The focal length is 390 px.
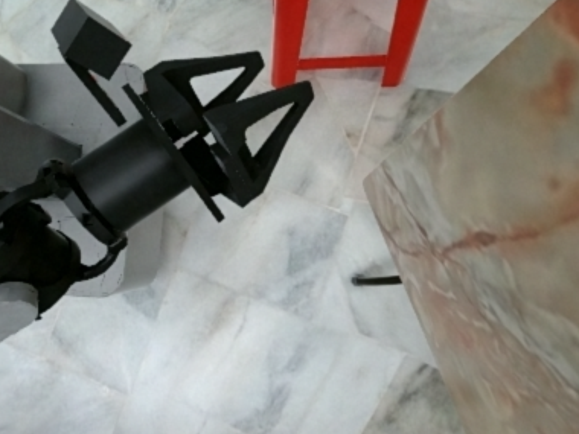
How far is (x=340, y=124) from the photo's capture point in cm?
103.4

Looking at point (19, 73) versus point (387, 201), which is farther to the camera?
point (19, 73)

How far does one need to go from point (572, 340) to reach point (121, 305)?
3.078ft

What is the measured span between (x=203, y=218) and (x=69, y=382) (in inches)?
20.88

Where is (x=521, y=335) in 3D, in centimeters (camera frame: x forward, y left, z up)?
(44.1, -23.5, -11.6)

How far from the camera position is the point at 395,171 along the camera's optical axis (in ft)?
1.939

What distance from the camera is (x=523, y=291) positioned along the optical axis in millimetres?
406

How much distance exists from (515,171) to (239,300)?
77.1cm

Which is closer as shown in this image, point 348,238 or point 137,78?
point 137,78

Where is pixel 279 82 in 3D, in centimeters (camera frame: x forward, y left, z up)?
(100.3, 3.0, 36.4)

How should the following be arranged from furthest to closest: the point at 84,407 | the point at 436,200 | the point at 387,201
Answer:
1. the point at 84,407
2. the point at 387,201
3. the point at 436,200

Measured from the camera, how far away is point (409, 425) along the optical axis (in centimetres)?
97.5

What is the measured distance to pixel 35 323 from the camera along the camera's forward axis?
1005 mm

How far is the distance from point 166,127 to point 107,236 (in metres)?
0.077

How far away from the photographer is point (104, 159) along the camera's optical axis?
226 millimetres

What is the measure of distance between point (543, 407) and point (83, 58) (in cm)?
53.4

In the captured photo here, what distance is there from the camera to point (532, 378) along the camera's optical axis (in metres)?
0.455

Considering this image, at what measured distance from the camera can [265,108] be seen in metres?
0.227

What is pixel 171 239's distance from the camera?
101.7cm

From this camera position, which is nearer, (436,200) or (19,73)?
(436,200)

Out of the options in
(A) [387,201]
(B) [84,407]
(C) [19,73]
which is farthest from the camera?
(B) [84,407]

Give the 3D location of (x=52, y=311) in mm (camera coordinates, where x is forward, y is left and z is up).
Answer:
(1007, 627, -240)

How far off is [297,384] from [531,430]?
565 millimetres
